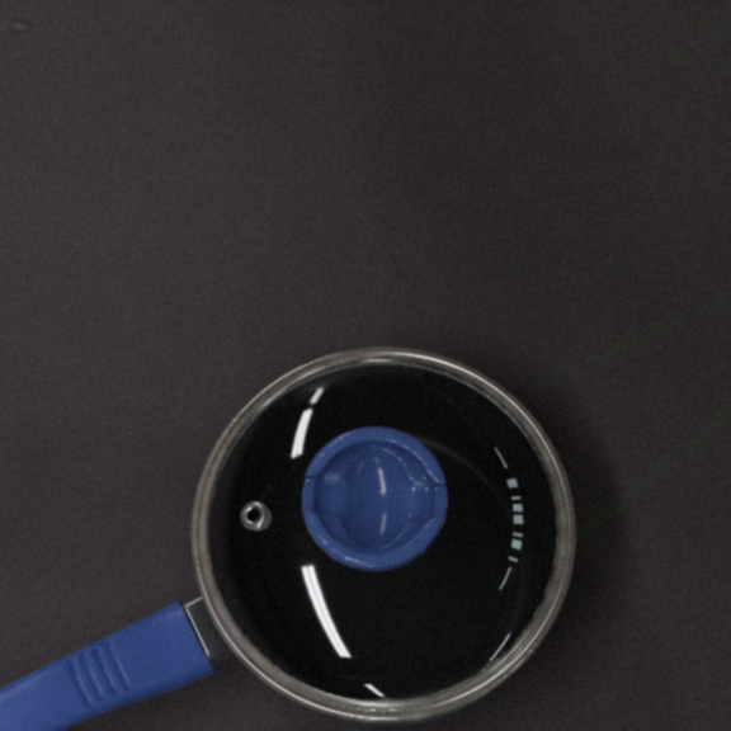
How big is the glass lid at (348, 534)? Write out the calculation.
Physical size ≈ 17.0 cm
Opposite edges: (191, 534), (575, 534)
Size in the image = 575 - 191 = 384 px
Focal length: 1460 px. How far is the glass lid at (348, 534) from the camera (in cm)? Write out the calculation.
Distance from the camera = focal length * physical size / size in the image = 1460 * 17.0 / 384 = 64.6 cm
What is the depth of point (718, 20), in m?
0.82
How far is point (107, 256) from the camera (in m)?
0.82
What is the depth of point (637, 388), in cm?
75.3
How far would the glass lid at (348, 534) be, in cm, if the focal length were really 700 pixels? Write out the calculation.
Distance from the camera = focal length * physical size / size in the image = 700 * 17.0 / 384 = 31.0 cm
